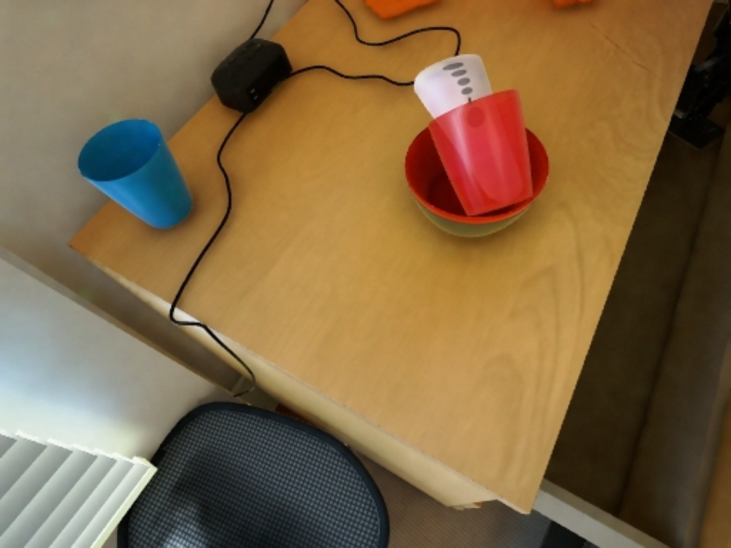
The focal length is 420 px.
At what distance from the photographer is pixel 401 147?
17.79 inches

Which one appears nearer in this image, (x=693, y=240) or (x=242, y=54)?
(x=242, y=54)

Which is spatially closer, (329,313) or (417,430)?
(417,430)

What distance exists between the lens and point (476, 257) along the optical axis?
37.7 cm

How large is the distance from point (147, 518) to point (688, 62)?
35.84 inches

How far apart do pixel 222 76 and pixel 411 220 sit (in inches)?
11.23

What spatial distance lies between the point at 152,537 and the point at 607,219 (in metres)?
0.717

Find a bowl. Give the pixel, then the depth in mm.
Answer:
[459, 226], 348 mm

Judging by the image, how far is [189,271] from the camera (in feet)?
1.334

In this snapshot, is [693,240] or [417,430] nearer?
[417,430]

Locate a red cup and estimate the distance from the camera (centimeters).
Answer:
[461, 140], 32.7 centimeters

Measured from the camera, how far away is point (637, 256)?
1.966 feet

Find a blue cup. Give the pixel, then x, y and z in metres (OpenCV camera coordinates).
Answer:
(112,153), at (-0.242, -0.115, 0.406)

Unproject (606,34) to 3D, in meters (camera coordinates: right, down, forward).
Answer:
(0.283, -0.282, 0.500)

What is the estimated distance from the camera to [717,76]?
0.563 meters

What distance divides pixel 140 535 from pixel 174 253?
465 mm

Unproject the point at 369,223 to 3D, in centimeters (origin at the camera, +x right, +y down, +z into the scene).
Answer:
(0.3, -4.9, 40.9)

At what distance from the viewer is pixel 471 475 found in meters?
0.294

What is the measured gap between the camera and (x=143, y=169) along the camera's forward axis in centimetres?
36.1

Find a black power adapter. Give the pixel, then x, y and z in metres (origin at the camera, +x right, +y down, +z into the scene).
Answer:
[271, 62], at (-0.111, -0.251, 0.502)

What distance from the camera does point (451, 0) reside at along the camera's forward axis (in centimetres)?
57.1
